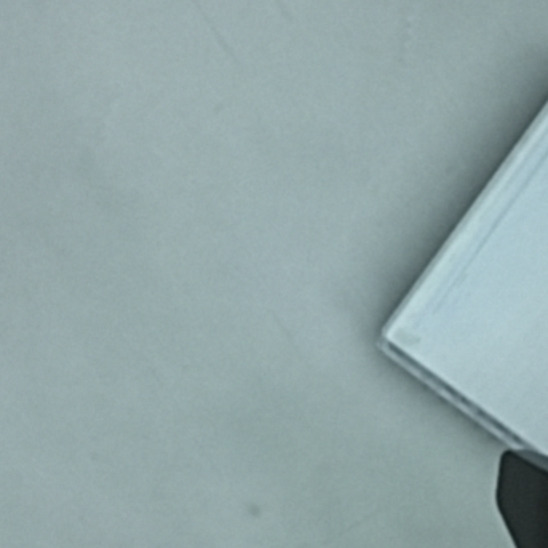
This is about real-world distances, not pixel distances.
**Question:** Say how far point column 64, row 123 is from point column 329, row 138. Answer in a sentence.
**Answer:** Measured point to point, point column 64, row 123 and point column 329, row 138 are 8.3 centimetres apart.

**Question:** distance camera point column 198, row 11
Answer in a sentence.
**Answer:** The depth of point column 198, row 11 is 19.6 centimetres.

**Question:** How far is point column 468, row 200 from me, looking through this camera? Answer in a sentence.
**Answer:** In camera coordinates, point column 468, row 200 has a depth of 19.7 centimetres.

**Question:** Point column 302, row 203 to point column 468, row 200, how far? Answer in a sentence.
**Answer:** Going straight from point column 302, row 203 to point column 468, row 200 covers 4.9 centimetres.

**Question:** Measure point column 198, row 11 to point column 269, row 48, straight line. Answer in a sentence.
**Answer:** The Euclidean distance from point column 198, row 11 to point column 269, row 48 measures 2.4 centimetres.

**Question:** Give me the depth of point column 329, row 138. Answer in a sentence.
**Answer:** The camera depth at point column 329, row 138 is 19.8 centimetres.

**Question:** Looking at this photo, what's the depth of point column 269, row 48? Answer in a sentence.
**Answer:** Looking through the camera, point column 269, row 48 is about 19.7 centimetres away.

